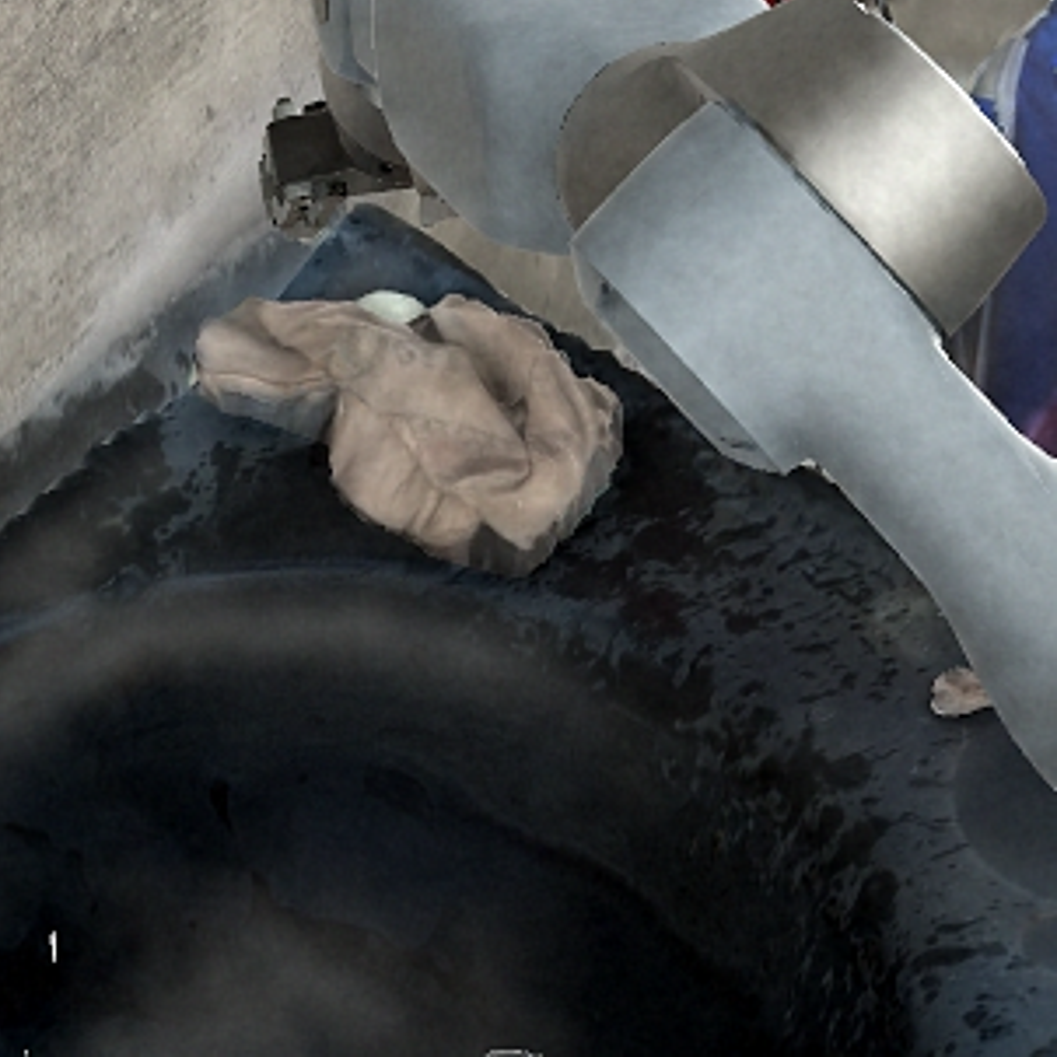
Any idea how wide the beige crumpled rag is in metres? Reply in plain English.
Approximately 0.09 m.

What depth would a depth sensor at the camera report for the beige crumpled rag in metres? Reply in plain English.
The beige crumpled rag sits about 2.21 m away.

